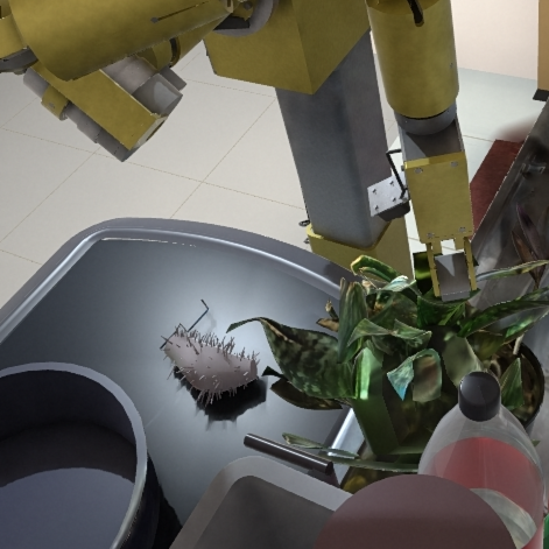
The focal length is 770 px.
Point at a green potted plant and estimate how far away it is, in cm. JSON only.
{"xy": [389, 375], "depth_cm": 66.9}
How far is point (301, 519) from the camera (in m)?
0.563
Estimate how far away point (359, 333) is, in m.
0.687
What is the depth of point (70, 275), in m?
1.211
